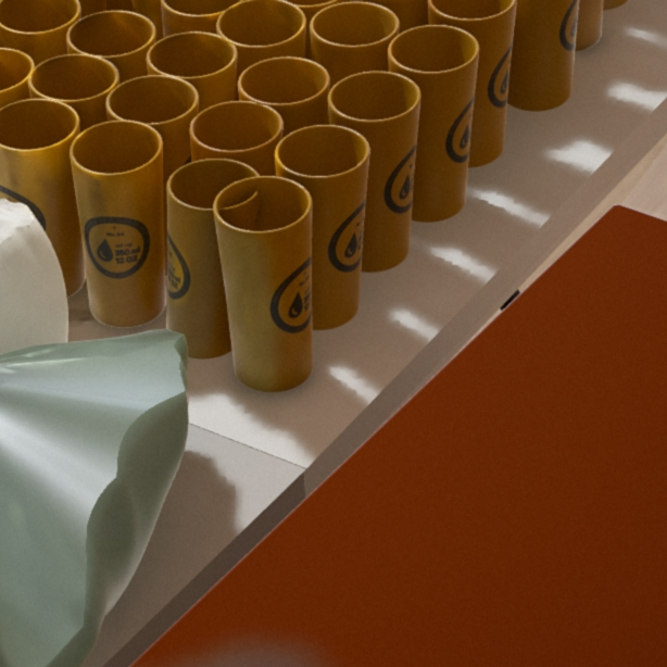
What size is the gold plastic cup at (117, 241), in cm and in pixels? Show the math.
Actual span ~ 14.9 cm
Edge pixels: (115, 120), (120, 327)
Span in the image = sqrt((120 - 115)**2 + (327 - 120)**2) = 207 px
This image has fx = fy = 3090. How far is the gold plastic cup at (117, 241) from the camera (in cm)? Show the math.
Depth = focal length * actual span / span in the image = 3090 * 14.9 / 207 = 222.4 cm
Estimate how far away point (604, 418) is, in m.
2.001
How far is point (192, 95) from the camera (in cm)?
220.2
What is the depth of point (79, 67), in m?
2.250
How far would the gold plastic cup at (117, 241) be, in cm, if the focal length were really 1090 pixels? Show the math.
Depth = focal length * actual span / span in the image = 1090 * 14.9 / 207 = 78.5 cm
